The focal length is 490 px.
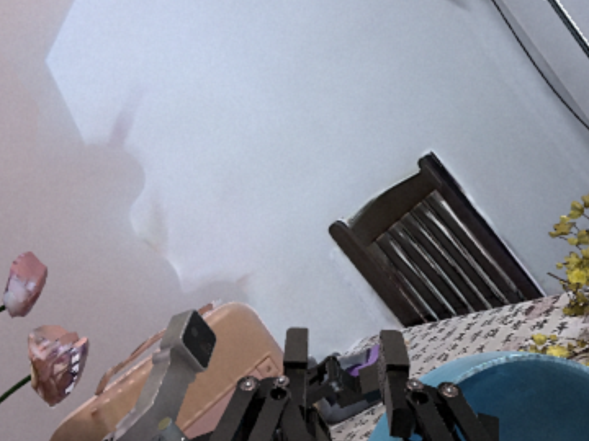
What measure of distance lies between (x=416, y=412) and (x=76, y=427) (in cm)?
60.6

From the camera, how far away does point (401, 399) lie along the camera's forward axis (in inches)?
5.91

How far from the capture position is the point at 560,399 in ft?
0.810

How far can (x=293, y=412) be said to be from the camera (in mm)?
145

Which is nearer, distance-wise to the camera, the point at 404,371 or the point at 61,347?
the point at 404,371

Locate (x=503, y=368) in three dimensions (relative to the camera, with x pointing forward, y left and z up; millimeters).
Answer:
(243, -104, -73)

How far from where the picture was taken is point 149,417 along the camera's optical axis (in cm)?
35.7

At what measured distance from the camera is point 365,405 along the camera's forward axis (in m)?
0.710

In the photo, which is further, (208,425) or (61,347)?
(208,425)

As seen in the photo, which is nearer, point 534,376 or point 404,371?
point 404,371

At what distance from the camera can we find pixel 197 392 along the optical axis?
682mm

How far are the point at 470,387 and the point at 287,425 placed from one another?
0.149 metres

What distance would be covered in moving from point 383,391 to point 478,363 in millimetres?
60

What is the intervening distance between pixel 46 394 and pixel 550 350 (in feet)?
1.645

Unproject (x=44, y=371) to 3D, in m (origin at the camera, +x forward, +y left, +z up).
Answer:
(0.517, 0.260, -0.156)

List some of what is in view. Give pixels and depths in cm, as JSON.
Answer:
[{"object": "pink flowers", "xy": [46, 376], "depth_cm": 51.8}]

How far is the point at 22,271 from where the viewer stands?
541 millimetres

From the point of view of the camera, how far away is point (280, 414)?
14.2cm
